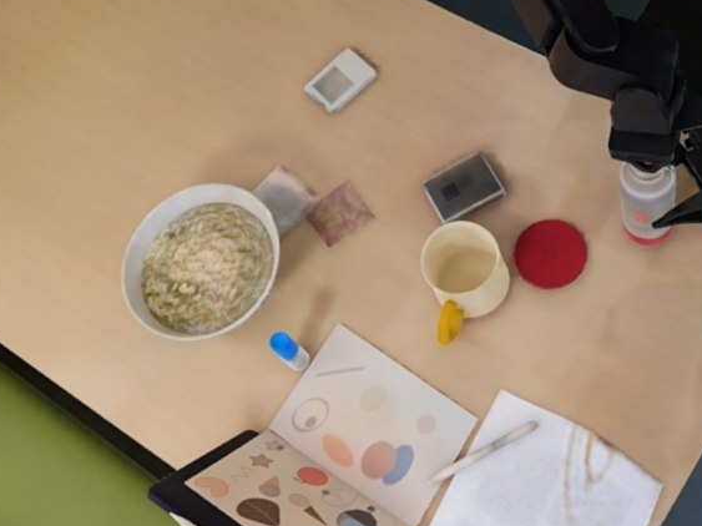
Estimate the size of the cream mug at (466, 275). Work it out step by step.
Physical span ≈ 12.0 cm
Edges: (454, 221), (475, 316)
Apparent span = sqrt((475 - 454)^2 + (316 - 221)^2) = 97 px
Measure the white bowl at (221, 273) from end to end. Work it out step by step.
Physical span ≈ 20.2 cm
Edges: (122, 261), (279, 261)
Apparent span = 279 - 122 = 157 px
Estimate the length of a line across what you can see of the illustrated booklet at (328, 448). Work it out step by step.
Physical span ≈ 22.3 cm
Edges: (278, 412), (422, 517)
Apparent span = sqrt((422 - 278)^2 + (517 - 412)^2) = 178 px
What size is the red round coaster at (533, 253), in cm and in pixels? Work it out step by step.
Physical span ≈ 9.4 cm
Edges: (512, 254), (586, 254)
Apparent span = 586 - 512 = 74 px
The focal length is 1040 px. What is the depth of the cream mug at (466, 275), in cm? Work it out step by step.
Depth = focal length * physical span / apparent span = 1040 * 12.0 / 97 = 128.7 cm
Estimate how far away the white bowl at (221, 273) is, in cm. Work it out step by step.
Depth = focal length * physical span / apparent span = 1040 * 20.2 / 157 = 133.8 cm
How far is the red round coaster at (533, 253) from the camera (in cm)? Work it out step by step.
Depth = focal length * physical span / apparent span = 1040 * 9.4 / 74 = 132.1 cm
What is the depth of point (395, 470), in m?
1.230
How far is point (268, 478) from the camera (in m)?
1.198
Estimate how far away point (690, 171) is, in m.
1.265
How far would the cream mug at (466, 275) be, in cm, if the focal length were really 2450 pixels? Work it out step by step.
Depth = focal length * physical span / apparent span = 2450 * 12.0 / 97 = 303.1 cm
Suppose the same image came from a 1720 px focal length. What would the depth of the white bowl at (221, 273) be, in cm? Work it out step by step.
Depth = focal length * physical span / apparent span = 1720 * 20.2 / 157 = 221.3 cm
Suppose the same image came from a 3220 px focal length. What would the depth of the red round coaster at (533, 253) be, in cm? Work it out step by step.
Depth = focal length * physical span / apparent span = 3220 * 9.4 / 74 = 409.0 cm
